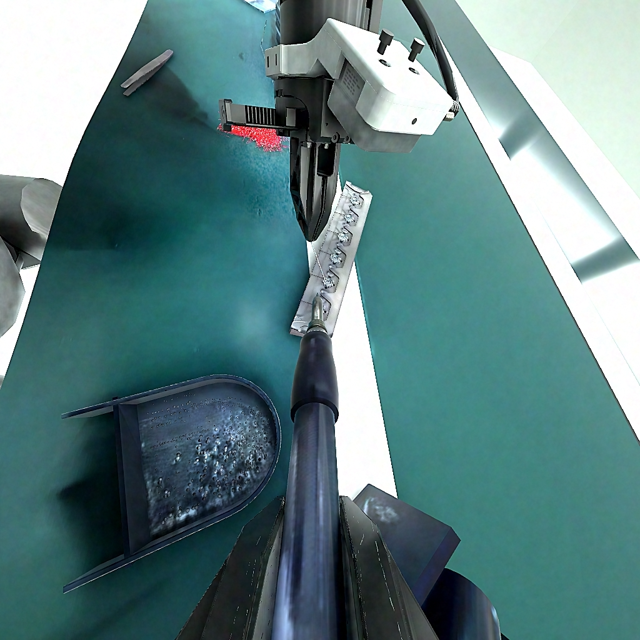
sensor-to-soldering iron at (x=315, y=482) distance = 7 cm
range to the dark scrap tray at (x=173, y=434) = 17 cm
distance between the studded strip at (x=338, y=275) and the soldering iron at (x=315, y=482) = 19 cm
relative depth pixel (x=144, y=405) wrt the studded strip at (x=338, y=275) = -7 cm
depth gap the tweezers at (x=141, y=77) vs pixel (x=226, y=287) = 8 cm
